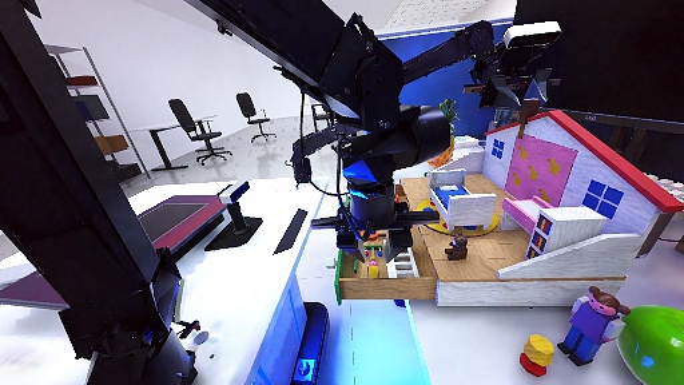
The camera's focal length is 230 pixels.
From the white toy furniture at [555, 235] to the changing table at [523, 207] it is 77 millimeters.
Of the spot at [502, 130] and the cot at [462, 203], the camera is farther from the spot at [502, 130].
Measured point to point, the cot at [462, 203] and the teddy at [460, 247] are 70 millimeters apart.
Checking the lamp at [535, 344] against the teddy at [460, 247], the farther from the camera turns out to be the teddy.
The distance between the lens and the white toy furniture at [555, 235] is 259 millimeters.
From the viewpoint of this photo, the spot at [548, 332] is 269 millimeters away.
